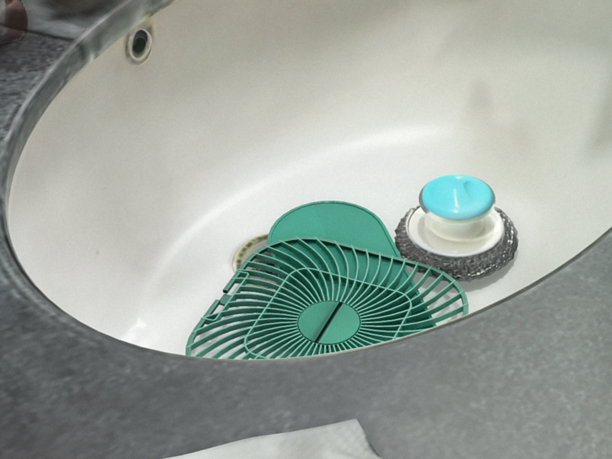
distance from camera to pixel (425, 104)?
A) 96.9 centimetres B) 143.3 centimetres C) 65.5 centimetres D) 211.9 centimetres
A) 96.9 centimetres
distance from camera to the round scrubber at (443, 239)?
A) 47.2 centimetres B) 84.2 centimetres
B) 84.2 centimetres
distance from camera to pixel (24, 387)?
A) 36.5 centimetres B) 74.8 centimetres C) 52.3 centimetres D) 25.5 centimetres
C) 52.3 centimetres
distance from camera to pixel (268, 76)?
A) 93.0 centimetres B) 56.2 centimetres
A) 93.0 centimetres
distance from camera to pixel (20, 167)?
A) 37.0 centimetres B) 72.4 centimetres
B) 72.4 centimetres
